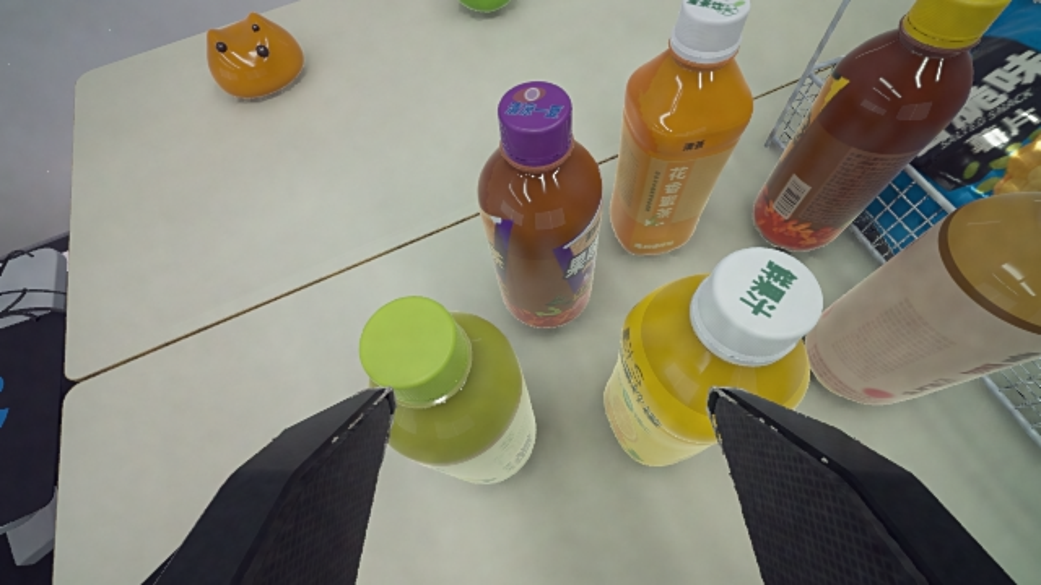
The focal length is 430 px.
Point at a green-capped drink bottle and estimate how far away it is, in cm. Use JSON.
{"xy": [487, 428], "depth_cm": 14.7}
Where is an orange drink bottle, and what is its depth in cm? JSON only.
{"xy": [698, 135], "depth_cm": 20.9}
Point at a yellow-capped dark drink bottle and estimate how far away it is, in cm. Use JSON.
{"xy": [913, 98], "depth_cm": 19.5}
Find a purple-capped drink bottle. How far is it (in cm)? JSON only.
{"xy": [545, 208], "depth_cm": 18.4}
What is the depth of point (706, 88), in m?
0.199
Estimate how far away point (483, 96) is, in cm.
41.3
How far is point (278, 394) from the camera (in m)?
0.293
